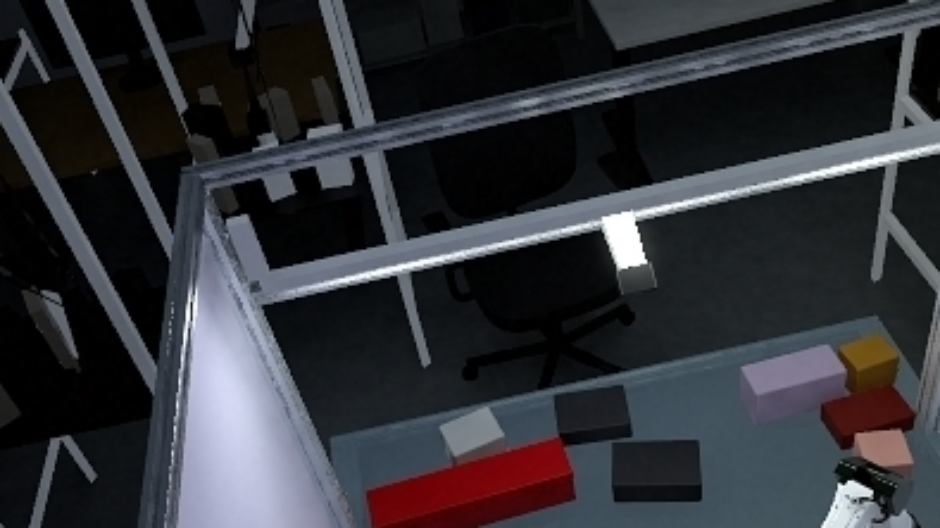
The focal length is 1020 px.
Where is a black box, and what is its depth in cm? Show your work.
Pixel: (629, 476)
Edge pixels: (612, 470), (702, 470)
Size in the image = 702 − 612 = 90 px
Real size ≈ 18.1 cm
Distance from the camera = focal length × real size ÷ size in the image = 1020 × 18.1 ÷ 90 = 205.1 cm
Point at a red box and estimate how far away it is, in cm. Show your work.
Pixel: (396, 514)
Edge pixels: (371, 523), (570, 467)
Size in the image = √((570 − 371)² + (523 − 467)²) = 207 px
Real size ≈ 42.1 cm
Distance from the camera = focal length × real size ÷ size in the image = 1020 × 42.1 ÷ 207 = 207.4 cm
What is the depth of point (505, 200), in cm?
323.2
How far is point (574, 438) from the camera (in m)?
2.226
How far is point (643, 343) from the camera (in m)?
3.514
